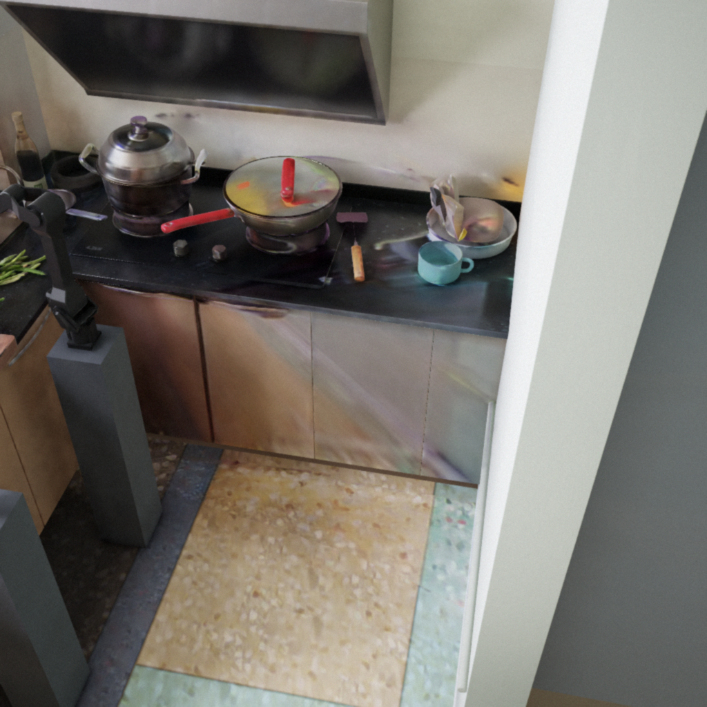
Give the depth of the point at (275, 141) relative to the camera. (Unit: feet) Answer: 8.5
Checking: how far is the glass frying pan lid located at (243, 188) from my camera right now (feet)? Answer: 7.7
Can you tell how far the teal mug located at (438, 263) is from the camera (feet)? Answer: 7.9
